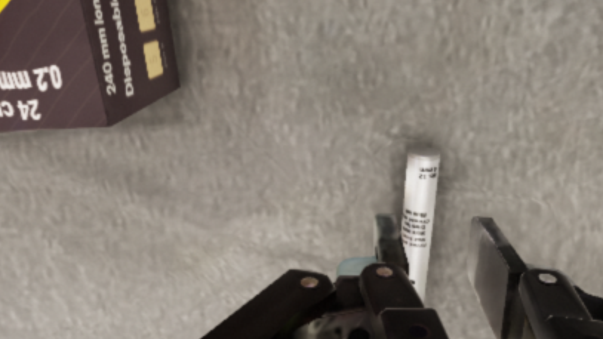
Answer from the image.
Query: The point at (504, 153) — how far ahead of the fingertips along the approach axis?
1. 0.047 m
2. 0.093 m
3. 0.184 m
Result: 1
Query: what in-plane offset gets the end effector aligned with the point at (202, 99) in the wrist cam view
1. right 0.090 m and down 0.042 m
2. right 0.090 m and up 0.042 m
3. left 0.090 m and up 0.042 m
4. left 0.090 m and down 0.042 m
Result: 3
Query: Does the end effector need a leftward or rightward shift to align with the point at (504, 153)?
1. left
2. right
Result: 2
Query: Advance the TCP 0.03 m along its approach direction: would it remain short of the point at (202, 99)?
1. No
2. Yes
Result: 2
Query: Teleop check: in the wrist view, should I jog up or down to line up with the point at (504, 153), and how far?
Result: Up 0.019 m
